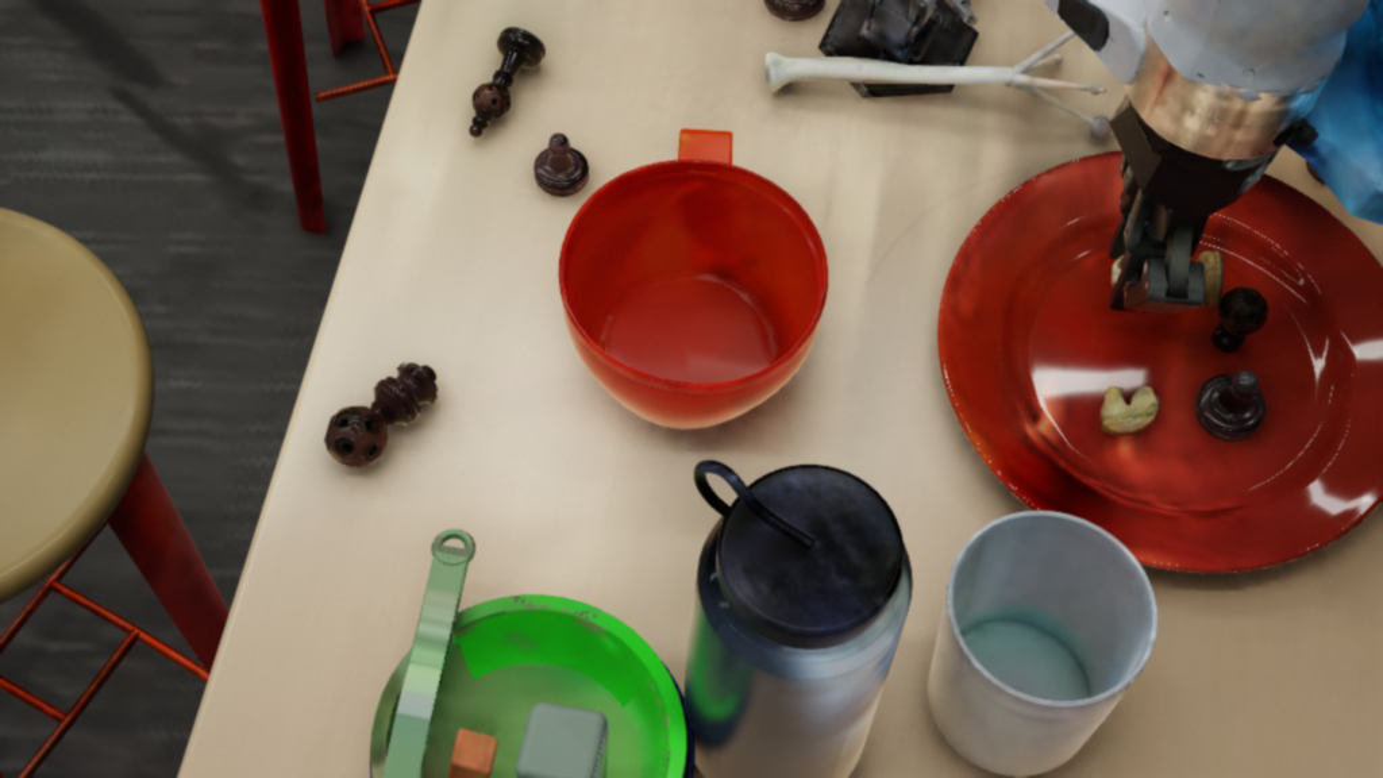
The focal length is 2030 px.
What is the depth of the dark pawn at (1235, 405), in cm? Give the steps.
Physical size ~ 3.7 cm
Edge pixels: (1196, 418), (1264, 397)
Size in the image = sqrt((1264 - 1196)**2 + (418 - 397)**2) = 71 px
Distance = focal length * physical size / size in the image = 2030 * 3.7 / 71 = 105.8 cm
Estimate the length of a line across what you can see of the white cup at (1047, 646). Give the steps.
Physical size ~ 9.1 cm
Edge pixels: (940, 623), (1143, 667)
Size in the image = sqrt((1143 - 940)**2 + (667 - 623)**2) = 208 px
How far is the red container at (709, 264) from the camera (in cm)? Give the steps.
Physical size ~ 14.2 cm
Edge pixels: (609, 181), (777, 391)
Size in the image = sqrt((777 - 609)**2 + (391 - 181)**2) = 269 px
Distance = focal length * physical size / size in the image = 2030 * 14.2 / 269 = 107.2 cm
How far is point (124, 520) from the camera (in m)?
1.47
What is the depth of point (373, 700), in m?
1.00
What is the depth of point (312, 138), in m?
2.14
